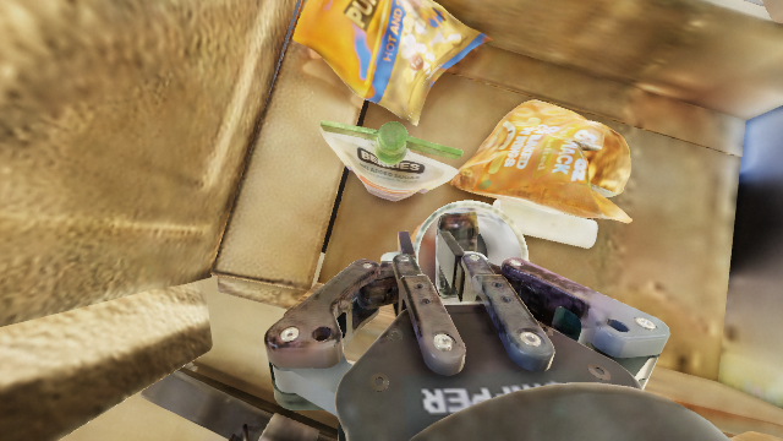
L/R of the orange snack bag at column 551, row 137 w.r.t. gripper = Right
L/R of the spot at column 211, row 192 w.r.t. gripper = Left
L/R of the spot at column 625, row 105 w.r.t. gripper = Right
the spot at column 406, row 203 relative to gripper = 0 centimetres left; 1 centimetre up; 7 centimetres forward
the orange snack bag at column 551, row 137 approach-axis distance ahead of gripper = 3 centimetres
Gripper-view vertical move to the orange snack bag at column 551, row 137 = Up
the spot at column 625, row 105 distance along gripper axis = 12 centimetres
